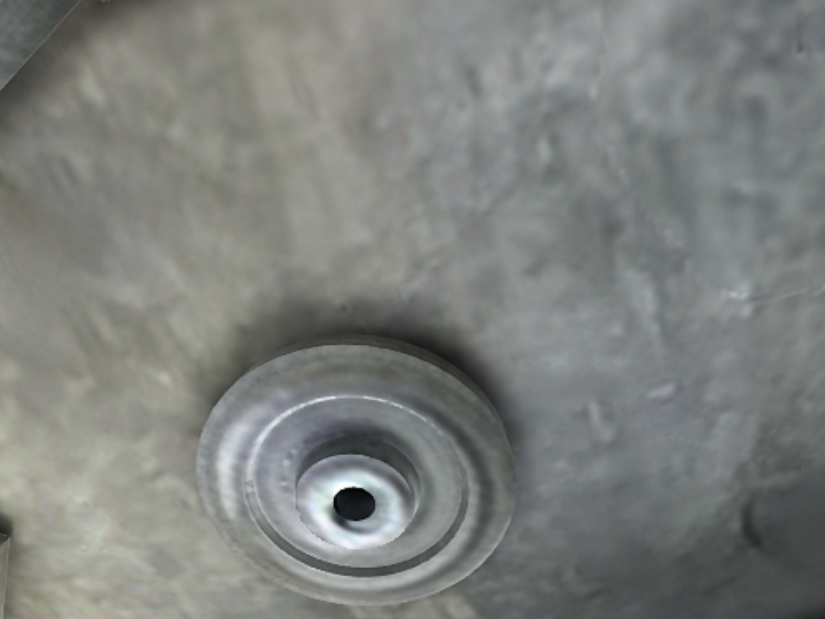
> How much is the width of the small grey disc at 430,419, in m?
0.096 m.
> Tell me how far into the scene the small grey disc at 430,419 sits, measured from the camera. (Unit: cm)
11.6 cm.
